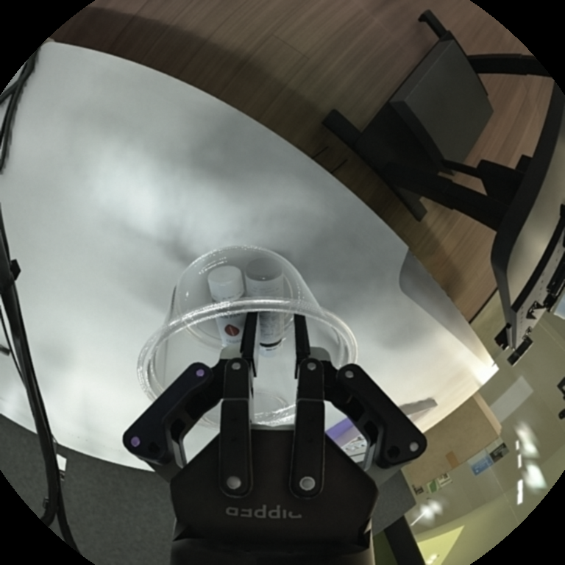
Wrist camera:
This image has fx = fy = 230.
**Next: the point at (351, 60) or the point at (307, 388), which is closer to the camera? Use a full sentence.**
Looking at the point at (351, 60) and the point at (307, 388), the camera sits closer to the point at (307, 388).

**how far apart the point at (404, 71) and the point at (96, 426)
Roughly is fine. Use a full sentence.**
The real-world distance between the point at (404, 71) and the point at (96, 426) is approximately 1.44 metres.

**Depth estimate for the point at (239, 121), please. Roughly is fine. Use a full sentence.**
The distance between the lens and the point at (239, 121) is 0.10 metres.

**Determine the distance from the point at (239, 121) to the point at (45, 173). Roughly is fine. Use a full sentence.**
Measured point to point, the point at (239, 121) and the point at (45, 173) are 0.13 metres apart.

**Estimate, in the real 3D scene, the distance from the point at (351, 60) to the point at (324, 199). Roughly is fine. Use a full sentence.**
The Euclidean distance from the point at (351, 60) to the point at (324, 199) measures 0.92 metres.

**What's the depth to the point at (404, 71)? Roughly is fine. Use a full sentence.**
The distance from the camera to the point at (404, 71) is 0.60 metres.

